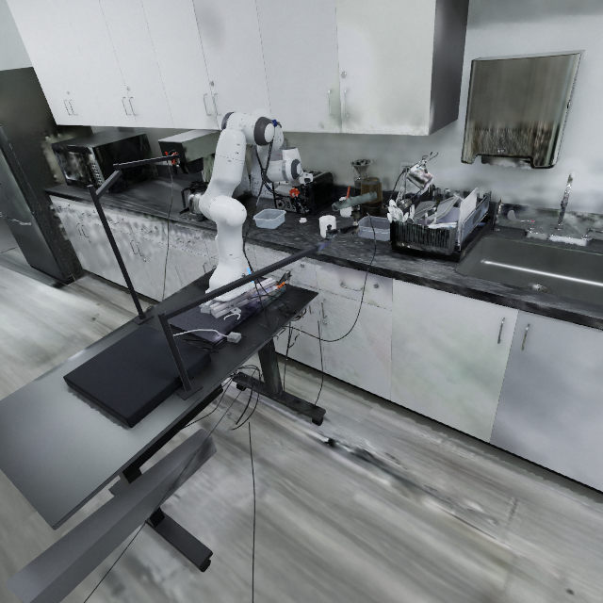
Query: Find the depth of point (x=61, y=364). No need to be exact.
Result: 1.5 metres.
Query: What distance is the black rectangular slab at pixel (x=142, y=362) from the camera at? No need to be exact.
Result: 1.4 metres.
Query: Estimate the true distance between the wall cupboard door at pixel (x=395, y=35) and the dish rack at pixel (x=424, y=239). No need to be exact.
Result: 0.8 metres.
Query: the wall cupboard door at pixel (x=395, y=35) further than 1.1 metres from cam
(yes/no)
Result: Yes.
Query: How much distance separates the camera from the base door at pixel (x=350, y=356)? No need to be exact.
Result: 2.1 metres.
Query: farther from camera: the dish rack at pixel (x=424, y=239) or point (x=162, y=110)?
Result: Point (x=162, y=110).
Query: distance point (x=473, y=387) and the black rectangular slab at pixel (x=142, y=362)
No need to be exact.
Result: 1.3 metres.
